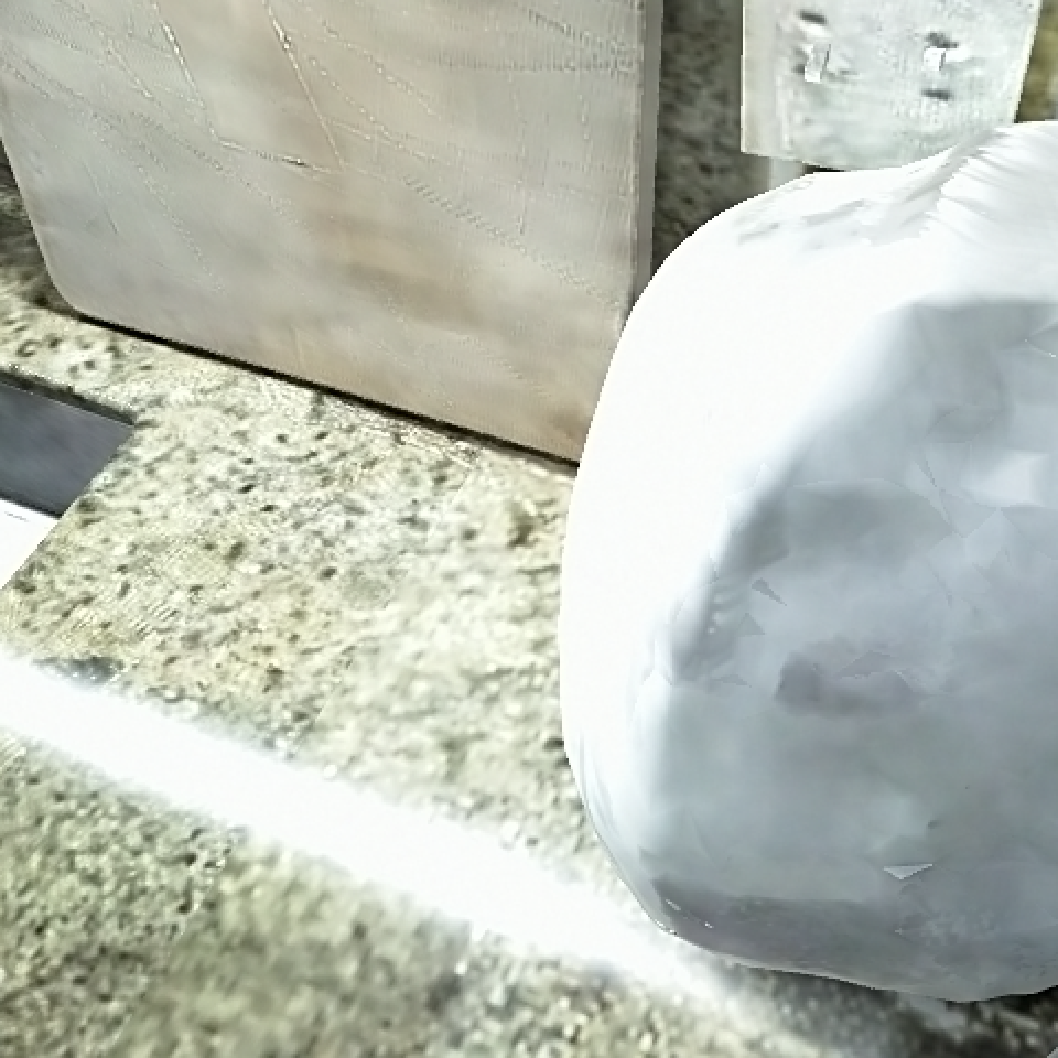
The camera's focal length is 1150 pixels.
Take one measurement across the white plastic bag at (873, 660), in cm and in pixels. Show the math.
Physical span ~ 26.6 cm
Opposite edges: (828, 976), (946, 150)
Span in pixels = sqrt((946 - 828)**2 + (976 - 150)**2) = 834 px
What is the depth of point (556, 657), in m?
0.521
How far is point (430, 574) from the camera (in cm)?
55.0
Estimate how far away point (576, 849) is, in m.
0.467
